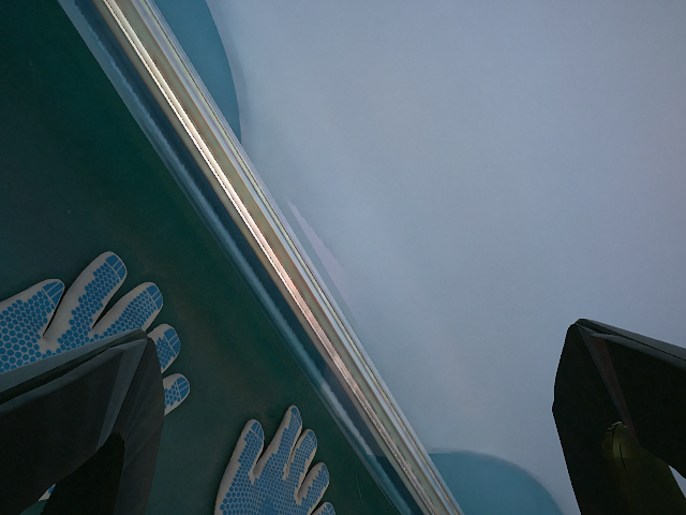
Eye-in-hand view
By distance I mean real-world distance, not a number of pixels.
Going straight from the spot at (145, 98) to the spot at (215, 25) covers 0.106 meters.
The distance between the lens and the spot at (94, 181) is 0.416 meters.
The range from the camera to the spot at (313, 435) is 0.557 meters.
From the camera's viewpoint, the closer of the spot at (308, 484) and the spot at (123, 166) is the spot at (123, 166).
